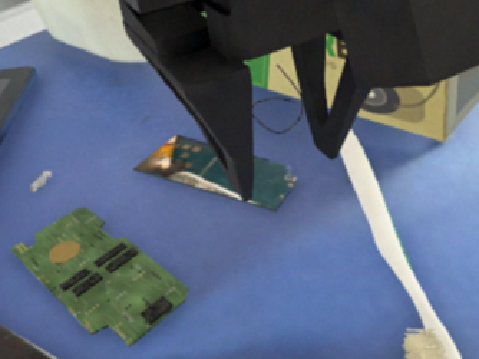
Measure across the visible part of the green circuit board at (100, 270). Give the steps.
Real size ≈ 4.3 cm
Endpoints: (64, 306), (130, 242)
Size in pixels = √((130 − 64)² + (306 − 242)²) = 92 px
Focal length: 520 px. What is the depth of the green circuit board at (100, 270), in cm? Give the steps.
Depth = focal length × real size ÷ size in pixels = 520 × 4.3 ÷ 92 = 24.3 cm
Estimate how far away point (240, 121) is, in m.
0.17
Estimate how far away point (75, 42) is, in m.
0.45
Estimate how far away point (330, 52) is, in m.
0.32
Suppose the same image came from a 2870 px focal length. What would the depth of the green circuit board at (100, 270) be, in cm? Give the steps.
Depth = focal length × real size ÷ size in pixels = 2870 × 4.3 ÷ 92 = 134.1 cm
